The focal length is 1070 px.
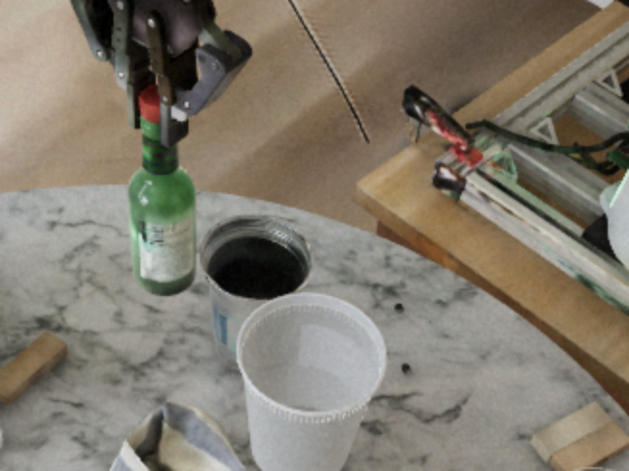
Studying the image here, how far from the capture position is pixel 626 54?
1.328 meters

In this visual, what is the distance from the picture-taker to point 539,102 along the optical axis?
1.267 metres

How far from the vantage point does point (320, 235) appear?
1.095 metres

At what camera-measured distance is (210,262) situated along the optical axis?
0.925m

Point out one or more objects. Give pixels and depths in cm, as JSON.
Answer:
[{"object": "wooden block", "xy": [33, 370], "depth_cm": 93.5}, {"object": "translucent plastic tub", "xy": [333, 371], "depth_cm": 90.7}]

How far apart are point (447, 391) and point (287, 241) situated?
20.4cm

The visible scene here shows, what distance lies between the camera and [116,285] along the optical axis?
1028 millimetres

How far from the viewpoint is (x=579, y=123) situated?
4.221 feet

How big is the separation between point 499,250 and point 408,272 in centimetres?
12.5

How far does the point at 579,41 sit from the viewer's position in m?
1.395

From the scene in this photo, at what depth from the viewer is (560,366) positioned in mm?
1005

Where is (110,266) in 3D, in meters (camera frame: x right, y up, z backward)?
(-0.198, -0.031, -1.044)

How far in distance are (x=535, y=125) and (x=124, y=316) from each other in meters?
0.525

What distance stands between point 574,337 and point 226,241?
375 mm

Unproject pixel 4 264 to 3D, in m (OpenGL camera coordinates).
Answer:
(-0.297, -0.029, -1.034)
